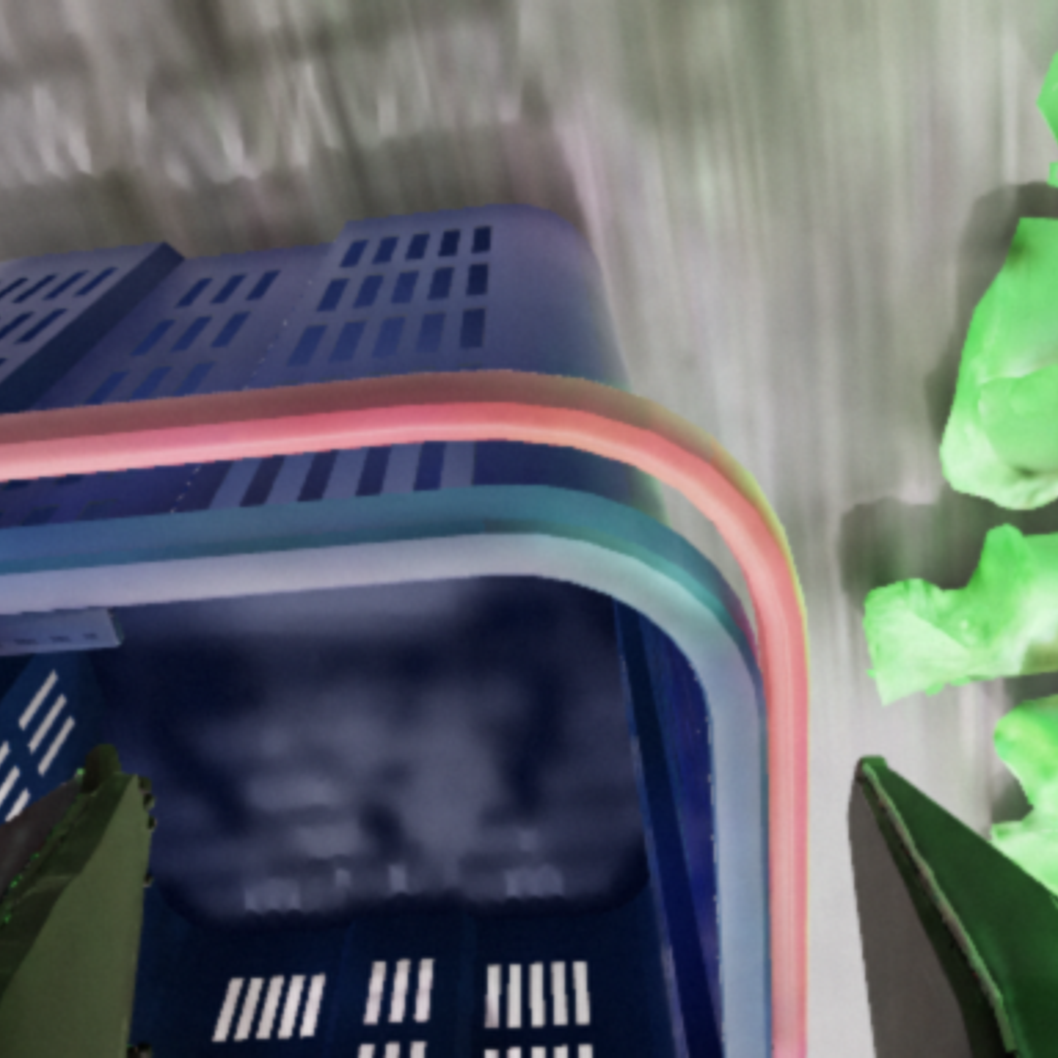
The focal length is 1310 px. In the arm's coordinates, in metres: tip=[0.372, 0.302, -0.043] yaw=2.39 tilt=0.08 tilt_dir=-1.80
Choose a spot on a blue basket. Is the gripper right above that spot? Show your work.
Blue basket: at (296, 568)
Going straight down, the gripper lands at: (507, 568)
Offset right in the picture ≈ -0.021 m
Offset up in the picture ≈ -0.001 m
Picture right, in the arm's axes = (cos(yaw), sin(yaw)) = (cos(2.39), sin(2.39)) = (-0.731, 0.683)
Picture up, in the arm's axes = (-sin(yaw), cos(yaw)) = (-0.683, -0.731)
Move = offset right × picture right + offset up × picture up = -0.021 × (-0.731, 0.683) + (-0.001) × (-0.683, -0.731) = (0.016, -0.014) m
Goal = tip + move = (0.372, 0.302) + (0.016, -0.014) = (0.388, 0.288) m
Distance to move = √(0.016² + (-0.014)²) = 0.021 m
Lined up (within 0.02 m)? 0.021 ≥ 0.02, so no
